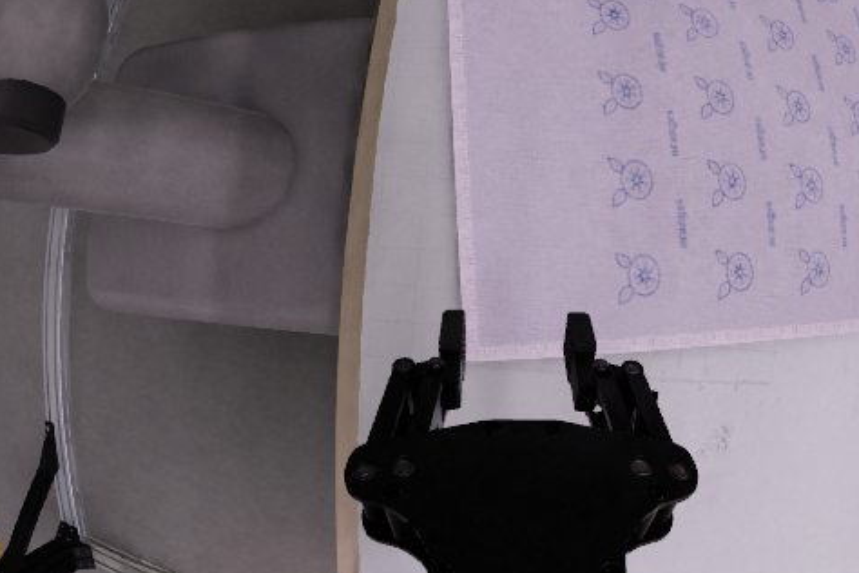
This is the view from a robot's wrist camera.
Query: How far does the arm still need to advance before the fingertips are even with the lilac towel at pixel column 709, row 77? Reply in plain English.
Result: That'd be 5.8 inches.
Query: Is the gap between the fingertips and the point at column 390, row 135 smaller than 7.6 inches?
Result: Yes
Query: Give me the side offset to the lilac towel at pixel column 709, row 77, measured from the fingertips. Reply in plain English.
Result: Something like 4.7 inches right.
